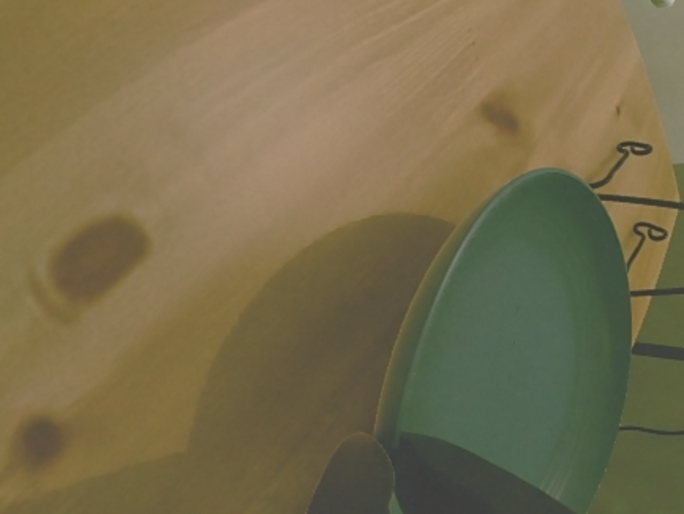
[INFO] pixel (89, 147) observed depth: 0.132 m
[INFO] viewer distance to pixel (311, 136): 0.181 m
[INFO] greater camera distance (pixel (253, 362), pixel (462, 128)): pixel (462, 128)
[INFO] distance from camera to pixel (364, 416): 0.199 m
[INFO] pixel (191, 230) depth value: 0.153 m
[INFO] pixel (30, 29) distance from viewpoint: 0.118 m
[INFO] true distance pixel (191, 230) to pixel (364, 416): 0.105 m
